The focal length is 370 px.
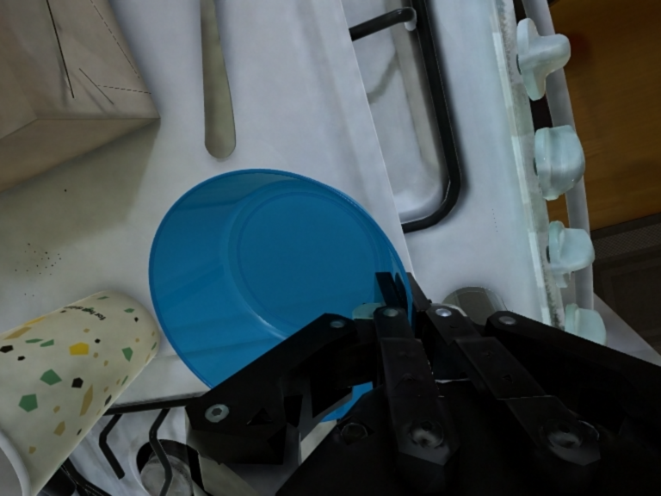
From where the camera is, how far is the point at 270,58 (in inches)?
7.23

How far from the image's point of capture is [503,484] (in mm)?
70

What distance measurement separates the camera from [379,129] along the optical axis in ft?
0.818

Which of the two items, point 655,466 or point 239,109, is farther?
point 239,109

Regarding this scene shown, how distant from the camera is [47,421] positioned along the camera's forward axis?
16.6 cm

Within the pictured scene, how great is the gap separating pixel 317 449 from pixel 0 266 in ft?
0.994

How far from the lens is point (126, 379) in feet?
0.731

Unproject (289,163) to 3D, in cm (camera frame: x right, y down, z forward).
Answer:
(-2.2, -4.6, 20.0)

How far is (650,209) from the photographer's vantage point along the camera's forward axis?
42.02 inches

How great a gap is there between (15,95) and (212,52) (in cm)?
8.6

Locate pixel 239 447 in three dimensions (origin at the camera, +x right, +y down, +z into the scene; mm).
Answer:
(-19, 42, 77)

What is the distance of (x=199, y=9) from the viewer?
182 mm

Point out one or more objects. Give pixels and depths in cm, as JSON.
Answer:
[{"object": "grating", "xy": [400, 15], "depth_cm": 18.0}, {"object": "knob", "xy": [579, 245], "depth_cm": 27.8}, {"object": "metal spoon", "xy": [214, 101], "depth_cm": 19.3}]

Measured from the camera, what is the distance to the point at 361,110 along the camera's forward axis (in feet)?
0.606

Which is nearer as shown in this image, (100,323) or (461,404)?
(461,404)

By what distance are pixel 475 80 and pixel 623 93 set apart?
1069 millimetres

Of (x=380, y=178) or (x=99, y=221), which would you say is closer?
(x=380, y=178)

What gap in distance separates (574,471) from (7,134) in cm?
19.7
